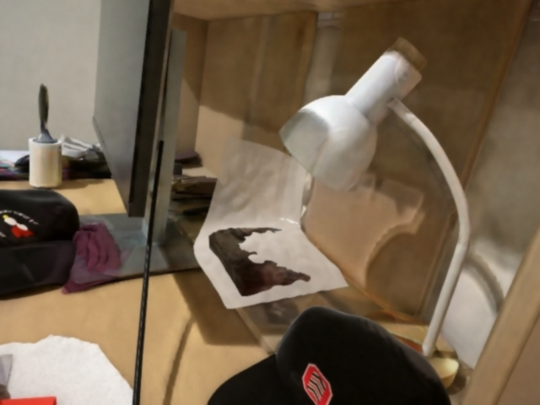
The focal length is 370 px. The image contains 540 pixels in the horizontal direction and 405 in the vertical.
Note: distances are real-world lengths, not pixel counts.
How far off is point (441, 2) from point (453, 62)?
3.40 inches

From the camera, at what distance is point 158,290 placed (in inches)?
21.87

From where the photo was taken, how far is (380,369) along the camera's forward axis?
340mm

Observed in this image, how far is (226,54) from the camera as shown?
1069mm

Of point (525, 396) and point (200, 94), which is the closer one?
point (525, 396)

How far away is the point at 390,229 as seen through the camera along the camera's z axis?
0.572 m

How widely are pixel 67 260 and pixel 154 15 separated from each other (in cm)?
39.8

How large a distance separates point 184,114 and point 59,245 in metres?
0.759

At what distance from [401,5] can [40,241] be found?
0.658 m

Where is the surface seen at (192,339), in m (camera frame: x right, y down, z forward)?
(-0.099, 0.175, 0.469)

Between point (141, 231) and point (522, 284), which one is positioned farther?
point (141, 231)

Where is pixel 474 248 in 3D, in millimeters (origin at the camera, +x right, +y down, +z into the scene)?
(271, 61, 486)

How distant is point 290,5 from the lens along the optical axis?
2.380 ft

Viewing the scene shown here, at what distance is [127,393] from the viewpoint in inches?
14.61

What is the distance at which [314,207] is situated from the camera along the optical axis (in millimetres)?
734

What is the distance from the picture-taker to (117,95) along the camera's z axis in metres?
0.489

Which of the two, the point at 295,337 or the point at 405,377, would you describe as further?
the point at 295,337
